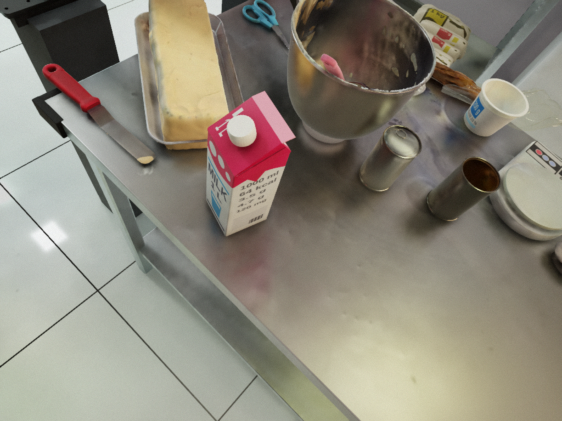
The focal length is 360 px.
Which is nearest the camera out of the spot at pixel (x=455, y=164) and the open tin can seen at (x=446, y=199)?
open tin can seen at (x=446, y=199)
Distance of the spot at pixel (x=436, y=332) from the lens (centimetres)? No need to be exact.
54
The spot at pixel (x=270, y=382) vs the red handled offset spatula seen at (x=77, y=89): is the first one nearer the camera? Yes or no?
no
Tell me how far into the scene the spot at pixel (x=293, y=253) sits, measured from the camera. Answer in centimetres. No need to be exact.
56
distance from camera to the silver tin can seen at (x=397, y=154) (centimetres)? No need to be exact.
55
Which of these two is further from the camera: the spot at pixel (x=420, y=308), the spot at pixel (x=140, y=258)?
spot at pixel (x=140, y=258)
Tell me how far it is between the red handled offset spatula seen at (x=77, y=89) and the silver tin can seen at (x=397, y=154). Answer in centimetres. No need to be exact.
53
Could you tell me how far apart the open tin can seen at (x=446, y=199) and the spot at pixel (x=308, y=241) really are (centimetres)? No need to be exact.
24
